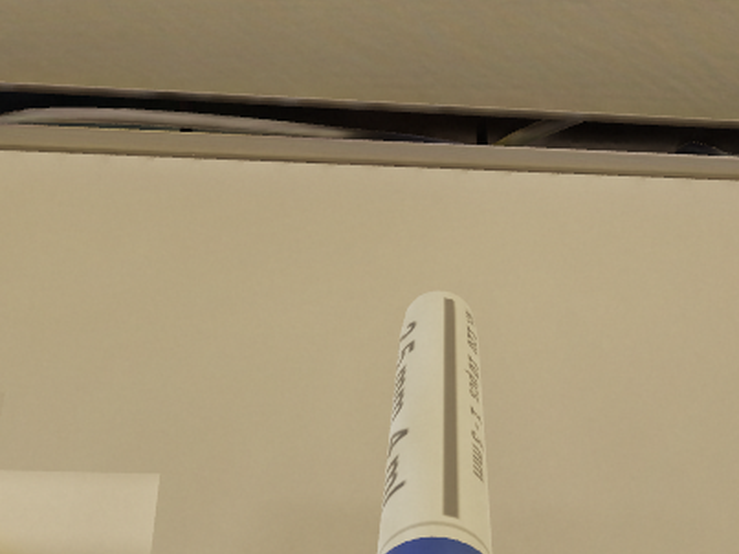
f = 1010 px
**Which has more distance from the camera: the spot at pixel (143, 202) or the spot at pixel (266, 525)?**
the spot at pixel (143, 202)

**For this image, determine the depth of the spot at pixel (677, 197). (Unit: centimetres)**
~33.8 cm

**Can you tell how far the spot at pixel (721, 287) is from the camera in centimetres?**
~32.3 cm

